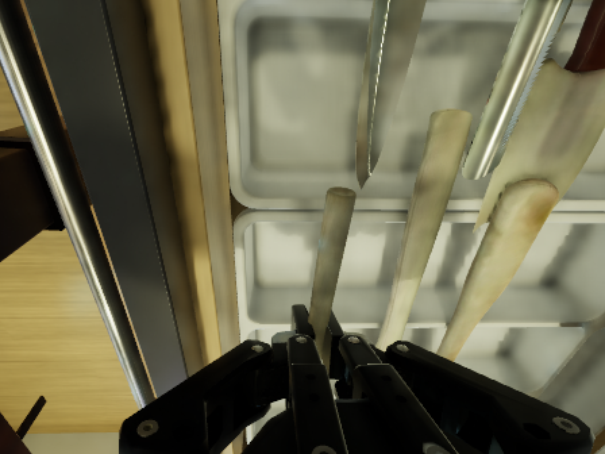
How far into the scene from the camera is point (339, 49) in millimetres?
183

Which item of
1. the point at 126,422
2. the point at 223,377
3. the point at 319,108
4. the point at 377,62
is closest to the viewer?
the point at 126,422

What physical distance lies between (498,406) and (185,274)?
127 millimetres

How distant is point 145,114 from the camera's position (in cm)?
9.6

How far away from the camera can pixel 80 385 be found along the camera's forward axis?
4.491 feet

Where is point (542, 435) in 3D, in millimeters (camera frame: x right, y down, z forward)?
(64, 57, 84)

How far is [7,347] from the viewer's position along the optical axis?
1.217m

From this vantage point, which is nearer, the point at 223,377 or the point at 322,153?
the point at 223,377

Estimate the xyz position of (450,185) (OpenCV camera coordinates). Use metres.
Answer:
(0.076, -0.021, 0.172)

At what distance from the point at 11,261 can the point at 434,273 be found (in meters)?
1.424

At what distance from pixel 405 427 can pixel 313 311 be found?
0.066 m

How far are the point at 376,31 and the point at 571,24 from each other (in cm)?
12.5

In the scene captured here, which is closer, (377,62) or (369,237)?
(377,62)

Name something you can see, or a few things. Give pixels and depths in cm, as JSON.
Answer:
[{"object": "spatula", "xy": [544, 147], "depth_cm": 17.0}]

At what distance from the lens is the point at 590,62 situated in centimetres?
15.4

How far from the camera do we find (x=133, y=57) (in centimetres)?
8.8

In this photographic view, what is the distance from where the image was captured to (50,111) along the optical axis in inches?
4.38

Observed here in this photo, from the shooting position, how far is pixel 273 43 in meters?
0.178
